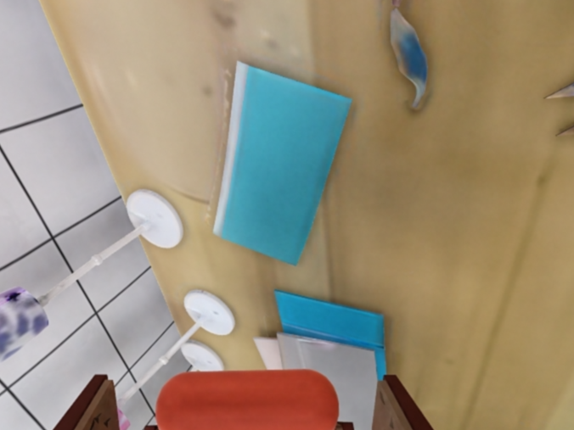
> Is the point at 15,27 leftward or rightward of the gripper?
left
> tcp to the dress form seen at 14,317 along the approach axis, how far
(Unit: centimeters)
10.9 centimeters
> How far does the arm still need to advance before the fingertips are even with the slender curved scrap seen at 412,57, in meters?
0.097 meters
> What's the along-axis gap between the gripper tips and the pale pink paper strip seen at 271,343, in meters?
0.216 meters
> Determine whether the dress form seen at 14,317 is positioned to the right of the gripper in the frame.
no
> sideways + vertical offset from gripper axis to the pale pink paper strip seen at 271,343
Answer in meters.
right 0.020 meters and down 0.118 meters
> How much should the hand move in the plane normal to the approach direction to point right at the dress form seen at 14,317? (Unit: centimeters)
left 14.5 centimeters and down 3.0 centimeters
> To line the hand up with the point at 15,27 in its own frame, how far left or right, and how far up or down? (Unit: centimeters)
left 18.8 centimeters and up 16.2 centimeters
